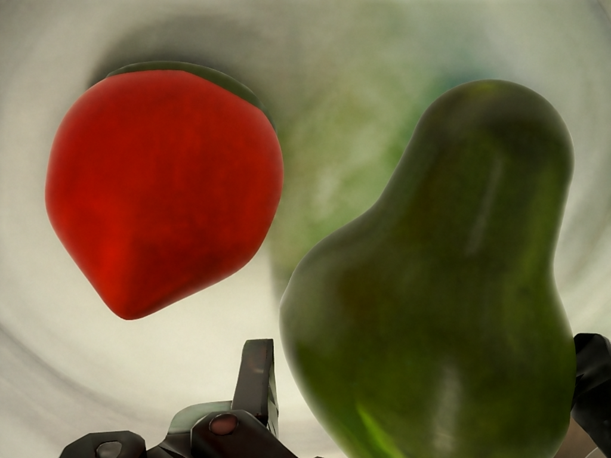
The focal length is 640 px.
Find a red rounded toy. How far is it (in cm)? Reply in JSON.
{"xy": [181, 209], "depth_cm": 10.6}
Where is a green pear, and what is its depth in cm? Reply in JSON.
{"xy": [417, 337], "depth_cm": 13.0}
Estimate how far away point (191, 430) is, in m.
0.112
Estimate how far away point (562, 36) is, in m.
0.144
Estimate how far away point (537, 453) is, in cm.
13.3
